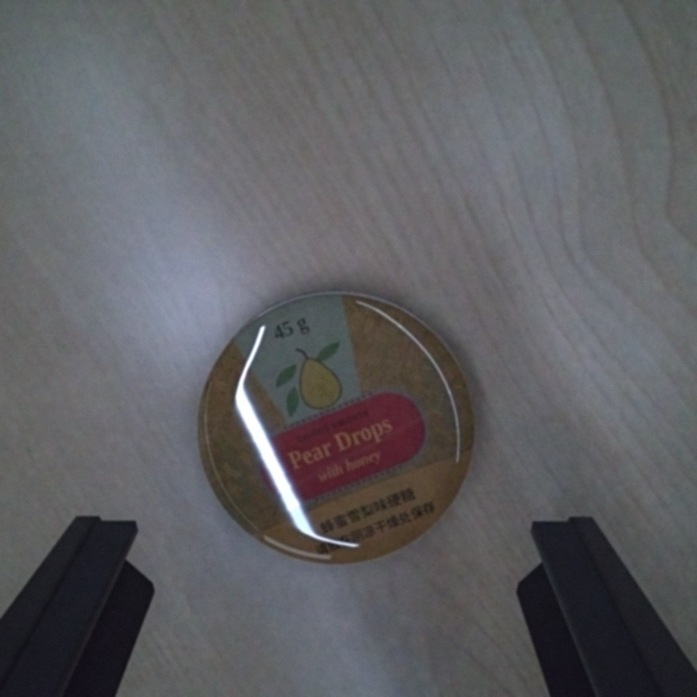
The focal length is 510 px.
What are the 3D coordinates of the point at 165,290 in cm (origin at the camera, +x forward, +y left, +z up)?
(14.4, 5.2, 1.6)

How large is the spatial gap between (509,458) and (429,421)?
4.1cm

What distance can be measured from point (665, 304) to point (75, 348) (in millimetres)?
170

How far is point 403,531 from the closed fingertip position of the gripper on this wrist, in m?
0.021

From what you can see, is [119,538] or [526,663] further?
[526,663]

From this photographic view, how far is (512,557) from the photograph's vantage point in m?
0.154

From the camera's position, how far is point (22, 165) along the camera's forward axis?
14.0 centimetres

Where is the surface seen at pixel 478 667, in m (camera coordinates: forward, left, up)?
(0.158, -0.040, -0.100)

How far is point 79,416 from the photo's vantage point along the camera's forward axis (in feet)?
0.487

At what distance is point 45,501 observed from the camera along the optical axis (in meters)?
0.152

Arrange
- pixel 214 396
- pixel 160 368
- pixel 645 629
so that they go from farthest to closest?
pixel 160 368, pixel 214 396, pixel 645 629

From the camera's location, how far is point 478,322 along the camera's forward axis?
145mm

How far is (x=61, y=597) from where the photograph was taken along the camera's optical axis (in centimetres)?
8.5

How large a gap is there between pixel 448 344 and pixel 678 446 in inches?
2.96

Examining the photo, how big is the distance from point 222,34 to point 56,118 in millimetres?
51

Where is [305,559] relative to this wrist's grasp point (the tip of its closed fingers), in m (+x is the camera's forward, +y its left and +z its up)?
(0.011, 0.008, -0.017)

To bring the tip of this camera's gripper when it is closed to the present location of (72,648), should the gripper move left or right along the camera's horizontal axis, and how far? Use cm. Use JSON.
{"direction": "left", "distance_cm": 4.0}

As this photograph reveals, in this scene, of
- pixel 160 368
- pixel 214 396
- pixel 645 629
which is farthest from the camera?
pixel 160 368

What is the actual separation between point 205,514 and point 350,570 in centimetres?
4.7

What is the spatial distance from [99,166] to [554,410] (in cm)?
14.7

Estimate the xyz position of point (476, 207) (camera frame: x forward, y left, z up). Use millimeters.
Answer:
(142, -36, 40)

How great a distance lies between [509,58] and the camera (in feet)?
0.450

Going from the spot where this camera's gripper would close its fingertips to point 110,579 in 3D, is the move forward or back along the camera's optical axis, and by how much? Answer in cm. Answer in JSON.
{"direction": "back", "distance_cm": 2.9}

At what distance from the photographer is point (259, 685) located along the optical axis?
0.520 ft

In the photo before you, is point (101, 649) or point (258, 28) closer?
point (101, 649)

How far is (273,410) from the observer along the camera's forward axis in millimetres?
124
